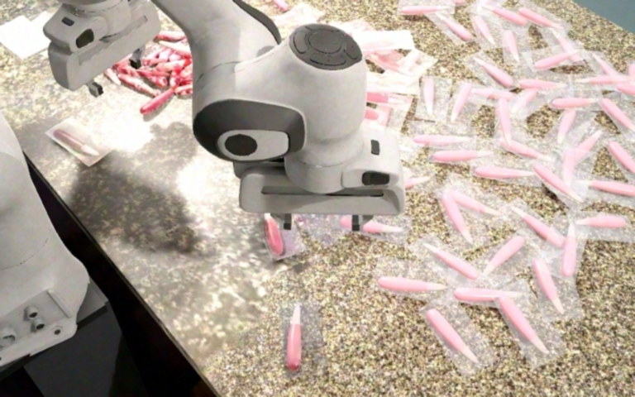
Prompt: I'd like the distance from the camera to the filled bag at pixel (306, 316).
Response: 96.0 centimetres

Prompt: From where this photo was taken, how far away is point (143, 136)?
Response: 119.2 centimetres

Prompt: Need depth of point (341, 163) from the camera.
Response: 72.7 centimetres

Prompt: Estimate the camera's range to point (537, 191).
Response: 113.0 centimetres

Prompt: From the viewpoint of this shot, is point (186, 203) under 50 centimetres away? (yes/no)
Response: no

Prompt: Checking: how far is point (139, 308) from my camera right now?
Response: 182.8 centimetres

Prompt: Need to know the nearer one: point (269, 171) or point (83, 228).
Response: point (269, 171)

